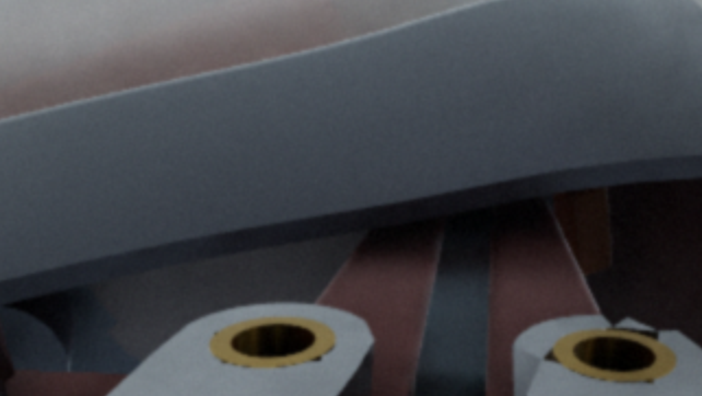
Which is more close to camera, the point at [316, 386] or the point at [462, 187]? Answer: point at [316, 386]
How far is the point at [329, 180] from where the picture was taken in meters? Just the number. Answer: 0.076
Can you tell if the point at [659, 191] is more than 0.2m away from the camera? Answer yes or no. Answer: No.
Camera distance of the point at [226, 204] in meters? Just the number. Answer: 0.075
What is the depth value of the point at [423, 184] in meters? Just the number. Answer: 0.072
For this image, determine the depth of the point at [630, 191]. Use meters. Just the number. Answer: 0.111
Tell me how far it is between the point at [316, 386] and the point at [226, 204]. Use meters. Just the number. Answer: 0.038
